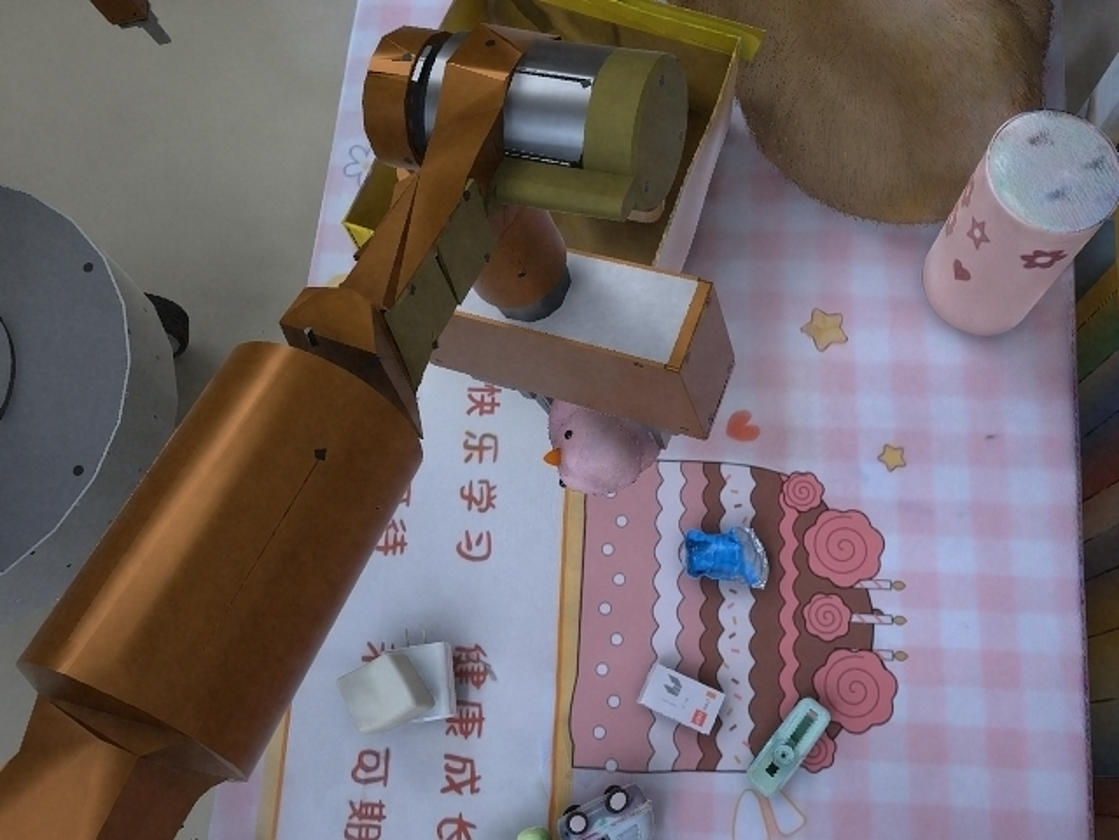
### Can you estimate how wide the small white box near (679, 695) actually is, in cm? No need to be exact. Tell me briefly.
I'd put it at 3 cm.

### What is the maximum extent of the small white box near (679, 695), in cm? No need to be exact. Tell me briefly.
I make the small white box near (679, 695) about 5 cm.

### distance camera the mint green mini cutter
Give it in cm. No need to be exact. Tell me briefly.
The mint green mini cutter sits about 73 cm away.

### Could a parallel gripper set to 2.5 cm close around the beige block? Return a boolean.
False

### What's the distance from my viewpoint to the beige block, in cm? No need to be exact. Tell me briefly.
I'd estimate 72 cm.

